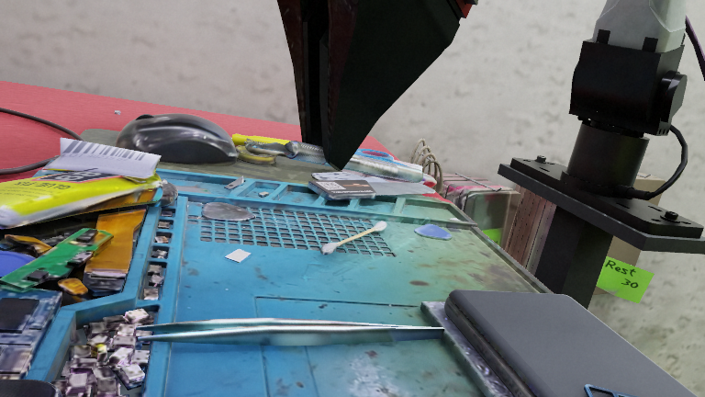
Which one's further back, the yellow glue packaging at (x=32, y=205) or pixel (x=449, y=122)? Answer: pixel (x=449, y=122)
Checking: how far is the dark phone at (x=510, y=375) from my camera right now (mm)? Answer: 218 mm
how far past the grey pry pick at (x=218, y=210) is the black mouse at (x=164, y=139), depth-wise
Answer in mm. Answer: 87 mm
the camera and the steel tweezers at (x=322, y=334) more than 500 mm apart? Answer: no
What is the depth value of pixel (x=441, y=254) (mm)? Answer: 363 mm
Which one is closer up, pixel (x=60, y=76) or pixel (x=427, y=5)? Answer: pixel (x=427, y=5)
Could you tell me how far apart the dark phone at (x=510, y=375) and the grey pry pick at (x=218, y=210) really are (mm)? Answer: 209 mm
